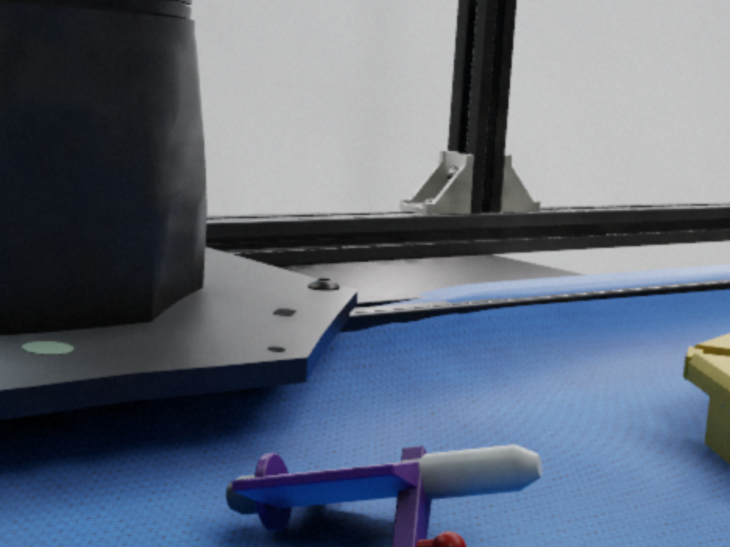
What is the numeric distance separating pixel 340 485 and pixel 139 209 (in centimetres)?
10.3

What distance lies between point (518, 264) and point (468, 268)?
1.38 inches

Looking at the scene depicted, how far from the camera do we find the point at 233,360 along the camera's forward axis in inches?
11.23

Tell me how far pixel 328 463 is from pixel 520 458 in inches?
2.69

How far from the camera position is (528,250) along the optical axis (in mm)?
661

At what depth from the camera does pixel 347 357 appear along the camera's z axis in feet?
1.162

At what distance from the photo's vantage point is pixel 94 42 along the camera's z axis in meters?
0.293

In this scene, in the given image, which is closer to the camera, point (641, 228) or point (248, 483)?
point (248, 483)

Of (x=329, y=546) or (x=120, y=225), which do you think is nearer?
(x=329, y=546)

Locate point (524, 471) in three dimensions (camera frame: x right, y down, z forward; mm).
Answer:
(27, 34, 231)

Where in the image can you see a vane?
(409,487)

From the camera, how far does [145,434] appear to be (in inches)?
11.62

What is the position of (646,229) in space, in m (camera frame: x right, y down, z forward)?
(0.151, -0.023, 0.727)

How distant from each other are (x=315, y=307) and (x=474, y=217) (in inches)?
11.65

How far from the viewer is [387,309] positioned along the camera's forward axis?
1.224ft

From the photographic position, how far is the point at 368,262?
1.960 ft

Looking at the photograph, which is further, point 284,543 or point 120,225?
point 120,225

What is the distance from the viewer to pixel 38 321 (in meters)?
0.294
